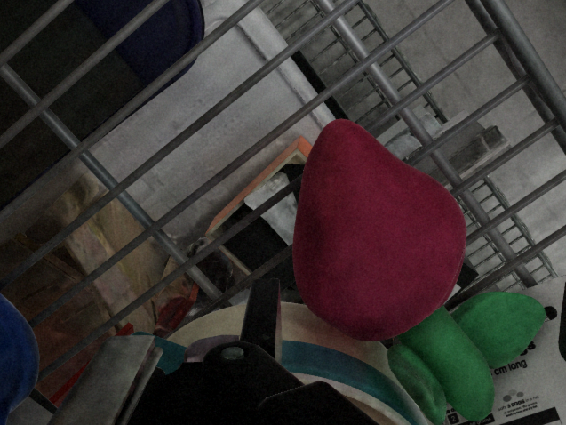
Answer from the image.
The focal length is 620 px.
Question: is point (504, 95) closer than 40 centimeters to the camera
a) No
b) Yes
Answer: b

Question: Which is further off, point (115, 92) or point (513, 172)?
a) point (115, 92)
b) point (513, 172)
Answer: b

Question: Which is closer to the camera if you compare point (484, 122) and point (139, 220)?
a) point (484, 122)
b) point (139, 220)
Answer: b

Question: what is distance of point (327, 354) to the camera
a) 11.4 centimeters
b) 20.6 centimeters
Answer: b

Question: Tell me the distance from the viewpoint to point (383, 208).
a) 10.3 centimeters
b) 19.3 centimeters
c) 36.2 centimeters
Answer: b

